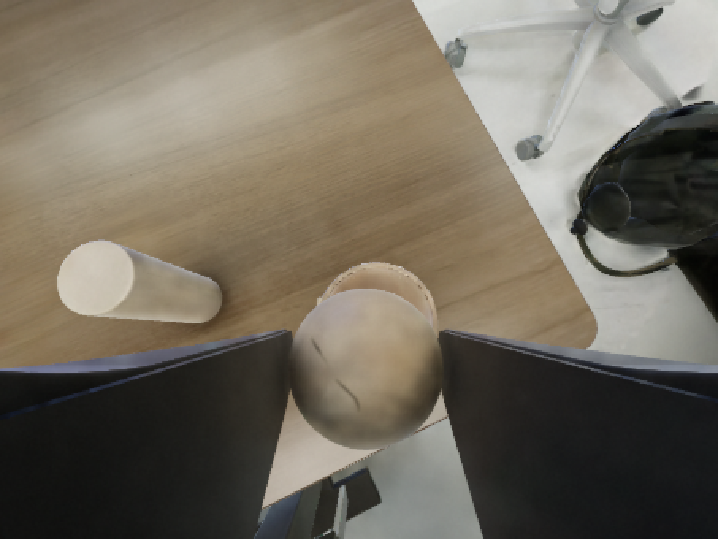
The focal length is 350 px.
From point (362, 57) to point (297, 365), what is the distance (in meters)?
0.245

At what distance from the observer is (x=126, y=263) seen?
0.136 metres

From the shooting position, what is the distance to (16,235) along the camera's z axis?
23.2 centimetres

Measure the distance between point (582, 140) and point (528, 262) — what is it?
101.5 cm

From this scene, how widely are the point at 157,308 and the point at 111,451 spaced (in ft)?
0.484

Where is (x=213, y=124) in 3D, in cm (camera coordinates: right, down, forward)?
(-10.2, -10.1, 24.6)

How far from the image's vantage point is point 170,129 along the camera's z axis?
245mm

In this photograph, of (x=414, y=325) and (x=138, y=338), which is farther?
(x=138, y=338)

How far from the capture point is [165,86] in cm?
25.1

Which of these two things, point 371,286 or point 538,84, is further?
point 538,84

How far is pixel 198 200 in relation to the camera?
23.6 centimetres

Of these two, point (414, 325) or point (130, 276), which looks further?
point (130, 276)

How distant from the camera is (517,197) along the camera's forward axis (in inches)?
9.30

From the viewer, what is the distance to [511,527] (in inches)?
2.19

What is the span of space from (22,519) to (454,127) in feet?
0.870

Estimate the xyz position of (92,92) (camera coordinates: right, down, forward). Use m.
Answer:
(-0.189, -0.126, 0.250)

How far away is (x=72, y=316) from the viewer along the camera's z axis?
0.730 ft
